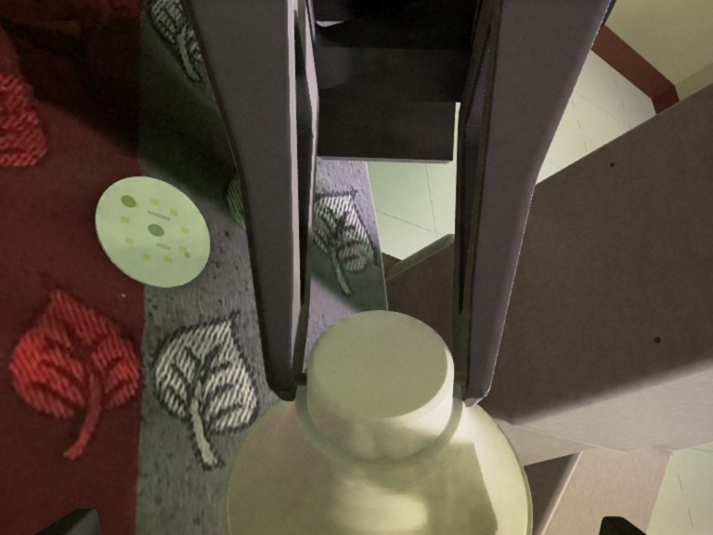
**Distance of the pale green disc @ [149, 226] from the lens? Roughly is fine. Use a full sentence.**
Looking through the camera, the pale green disc @ [149, 226] is about 32 cm away.

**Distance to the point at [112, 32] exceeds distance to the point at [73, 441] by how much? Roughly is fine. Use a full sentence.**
The additional distance from the camera to the point at [112, 32], beyond the point at [73, 441], is 9 cm.

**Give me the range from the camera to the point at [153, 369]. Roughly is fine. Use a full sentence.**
The image puts the point at [153, 369] at a depth of 29 cm.

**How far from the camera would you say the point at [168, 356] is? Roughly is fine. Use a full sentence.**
The point at [168, 356] has a depth from the camera of 30 cm.

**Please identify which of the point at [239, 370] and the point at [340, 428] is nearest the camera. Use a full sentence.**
For the point at [239, 370] versus the point at [340, 428], closer to the camera is the point at [340, 428].

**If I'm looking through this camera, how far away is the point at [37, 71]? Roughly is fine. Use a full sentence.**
The point at [37, 71] has a depth from the camera of 32 cm.

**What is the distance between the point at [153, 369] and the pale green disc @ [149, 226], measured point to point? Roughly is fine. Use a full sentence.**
The real-world distance between the point at [153, 369] and the pale green disc @ [149, 226] is approximately 7 cm.

